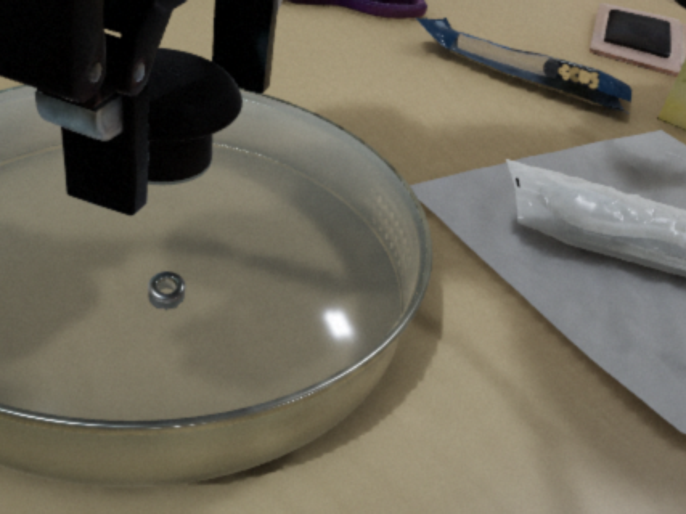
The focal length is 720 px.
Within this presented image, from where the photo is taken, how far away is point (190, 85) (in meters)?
0.23

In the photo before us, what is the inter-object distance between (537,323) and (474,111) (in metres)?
0.19

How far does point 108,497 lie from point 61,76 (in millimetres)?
122

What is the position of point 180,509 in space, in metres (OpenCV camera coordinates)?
(-0.047, 0.073, 0.208)

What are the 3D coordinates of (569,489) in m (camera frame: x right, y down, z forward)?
(0.074, 0.076, 0.235)

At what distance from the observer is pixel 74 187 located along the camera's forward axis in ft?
0.65

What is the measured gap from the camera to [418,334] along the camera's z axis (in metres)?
0.28

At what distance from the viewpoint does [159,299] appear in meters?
0.21

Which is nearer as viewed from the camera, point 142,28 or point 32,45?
point 32,45

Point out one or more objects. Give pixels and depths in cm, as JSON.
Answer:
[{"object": "snack wrapper", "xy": [556, 79], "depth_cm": 50.4}, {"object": "flat pink rectangle", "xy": [627, 29], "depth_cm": 57.9}]

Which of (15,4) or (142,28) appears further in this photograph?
(142,28)

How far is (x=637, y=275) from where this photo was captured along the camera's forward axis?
13.17 inches

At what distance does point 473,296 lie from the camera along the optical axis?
12.02 inches

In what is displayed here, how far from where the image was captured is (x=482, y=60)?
0.51m

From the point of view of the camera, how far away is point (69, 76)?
5.77 inches

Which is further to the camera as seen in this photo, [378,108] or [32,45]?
[378,108]

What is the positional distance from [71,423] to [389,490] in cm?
9.7
